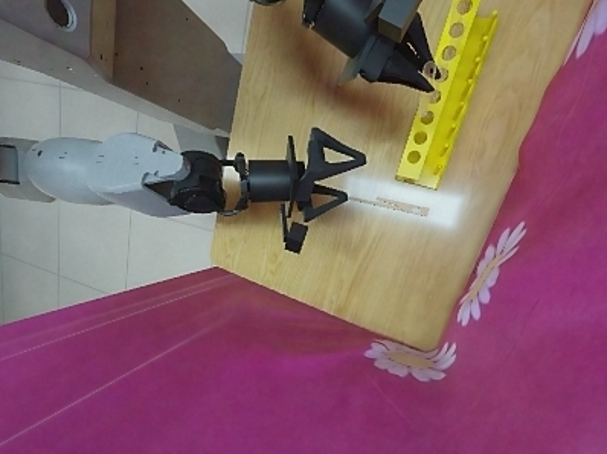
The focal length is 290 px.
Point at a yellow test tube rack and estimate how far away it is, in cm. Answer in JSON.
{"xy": [427, 168], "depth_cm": 57.8}
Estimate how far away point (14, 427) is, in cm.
28.5
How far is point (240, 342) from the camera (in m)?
0.506
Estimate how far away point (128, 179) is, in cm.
37.2
